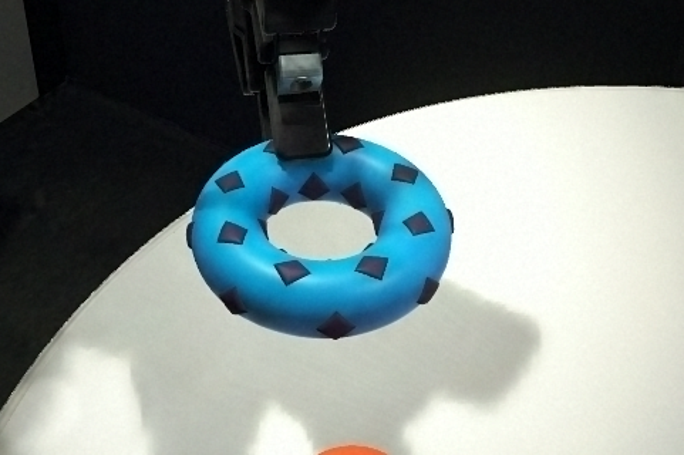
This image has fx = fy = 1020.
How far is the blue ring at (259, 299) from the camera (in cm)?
37.3
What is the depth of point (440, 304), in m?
0.636
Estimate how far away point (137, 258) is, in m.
0.661
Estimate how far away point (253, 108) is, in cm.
235.8
